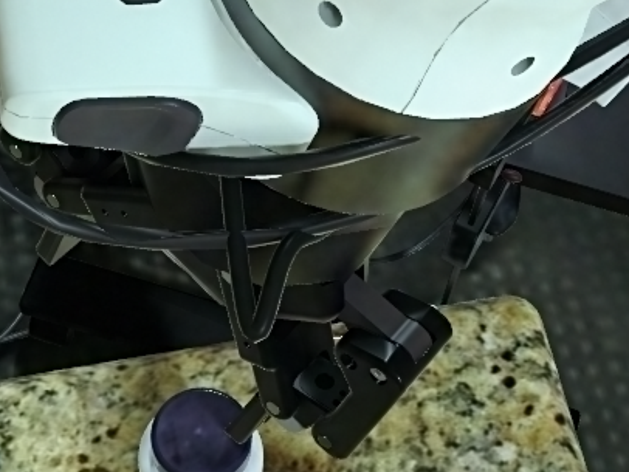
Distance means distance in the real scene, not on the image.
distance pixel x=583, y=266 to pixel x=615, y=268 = 0.04 m
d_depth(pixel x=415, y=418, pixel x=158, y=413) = 0.12 m
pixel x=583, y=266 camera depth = 1.91 m
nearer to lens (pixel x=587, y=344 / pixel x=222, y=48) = Pixel x=222, y=48
